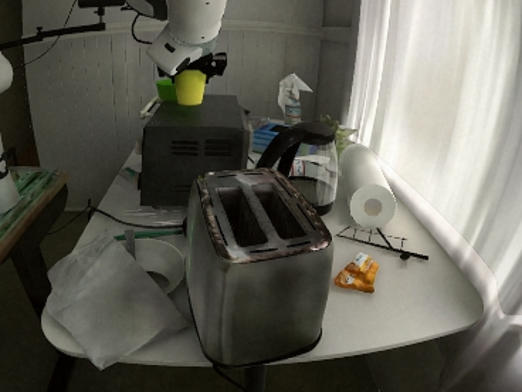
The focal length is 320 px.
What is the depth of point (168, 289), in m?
0.49
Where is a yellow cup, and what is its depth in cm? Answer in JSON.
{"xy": [189, 85], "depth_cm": 66.6}
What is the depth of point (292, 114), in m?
1.16
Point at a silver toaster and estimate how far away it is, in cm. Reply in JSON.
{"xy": [234, 300], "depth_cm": 31.7}
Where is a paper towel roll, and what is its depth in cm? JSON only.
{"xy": [365, 195], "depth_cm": 67.4}
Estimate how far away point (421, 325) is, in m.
0.44
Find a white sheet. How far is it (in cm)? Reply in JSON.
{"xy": [114, 311], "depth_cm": 43.1}
